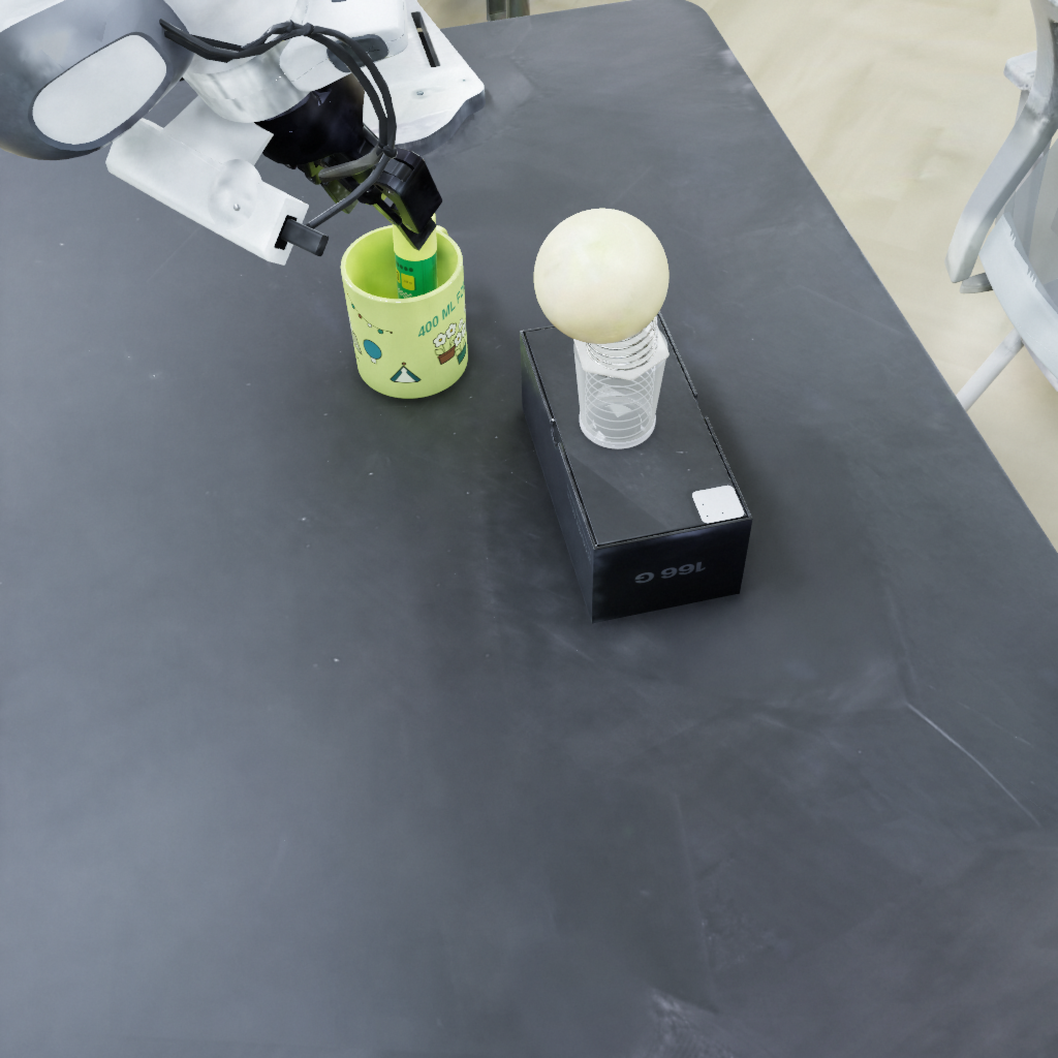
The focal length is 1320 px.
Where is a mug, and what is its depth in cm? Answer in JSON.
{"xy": [434, 323], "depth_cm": 92.9}
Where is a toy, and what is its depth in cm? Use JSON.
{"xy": [618, 271], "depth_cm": 68.4}
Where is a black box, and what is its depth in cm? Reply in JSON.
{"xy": [619, 580], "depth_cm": 81.6}
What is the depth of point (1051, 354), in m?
1.356
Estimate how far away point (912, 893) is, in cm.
72.7
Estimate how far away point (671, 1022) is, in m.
0.685
